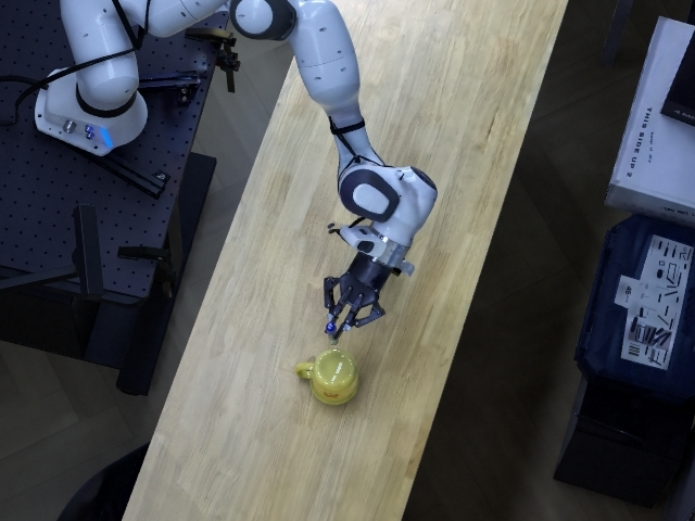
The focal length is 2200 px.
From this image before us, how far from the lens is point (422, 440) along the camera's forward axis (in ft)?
14.153

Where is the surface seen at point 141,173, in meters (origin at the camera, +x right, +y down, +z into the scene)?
(-0.412, -0.175, 4.395)

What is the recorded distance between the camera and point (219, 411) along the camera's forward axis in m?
4.325

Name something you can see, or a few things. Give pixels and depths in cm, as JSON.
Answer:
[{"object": "yellow mug", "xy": [332, 363], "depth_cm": 427.9}, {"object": "black carton", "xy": [616, 444], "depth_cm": 464.9}]

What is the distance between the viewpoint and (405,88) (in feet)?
15.084

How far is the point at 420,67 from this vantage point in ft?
15.146

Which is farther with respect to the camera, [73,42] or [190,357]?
[190,357]

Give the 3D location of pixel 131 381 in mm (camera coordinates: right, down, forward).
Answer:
(-487, 273, 4959)

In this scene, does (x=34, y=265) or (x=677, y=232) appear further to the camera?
(x=677, y=232)

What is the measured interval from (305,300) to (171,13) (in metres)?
0.704

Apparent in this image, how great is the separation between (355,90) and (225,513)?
0.864 meters

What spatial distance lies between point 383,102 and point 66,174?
0.679 m

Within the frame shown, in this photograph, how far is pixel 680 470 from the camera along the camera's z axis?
4.861 m

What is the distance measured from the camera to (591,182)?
17.319ft

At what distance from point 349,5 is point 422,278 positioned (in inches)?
25.12

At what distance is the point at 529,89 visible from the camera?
15.106ft

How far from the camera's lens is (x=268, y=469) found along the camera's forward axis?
4284mm

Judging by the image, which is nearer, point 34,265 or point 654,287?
point 34,265
